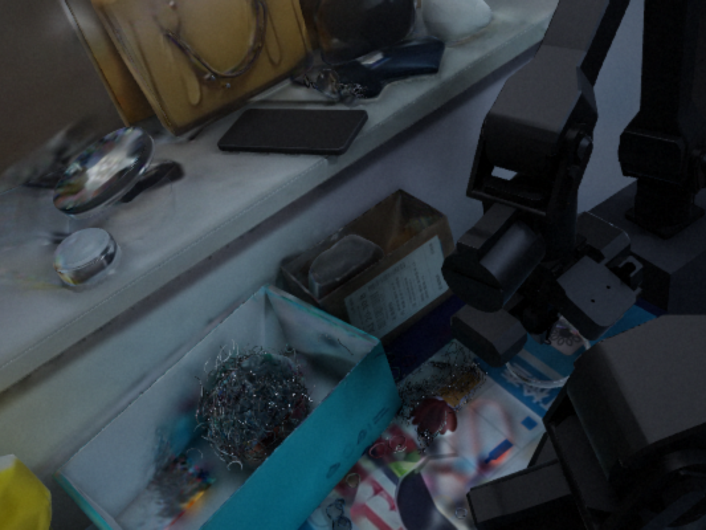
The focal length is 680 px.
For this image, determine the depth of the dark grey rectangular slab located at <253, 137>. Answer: Somewhere near 753 millimeters.
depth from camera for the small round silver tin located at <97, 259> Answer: It's about 637 millimeters away.
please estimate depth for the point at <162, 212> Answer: That's 704 millimeters.
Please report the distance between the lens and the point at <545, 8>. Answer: About 831 millimeters.
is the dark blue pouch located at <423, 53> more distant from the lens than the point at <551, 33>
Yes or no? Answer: yes
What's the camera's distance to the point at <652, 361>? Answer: I'd say 313 millimeters.
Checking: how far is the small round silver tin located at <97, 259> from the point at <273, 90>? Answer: Roughly 327 millimeters in a straight line.
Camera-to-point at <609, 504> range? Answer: Approximately 330 millimeters.
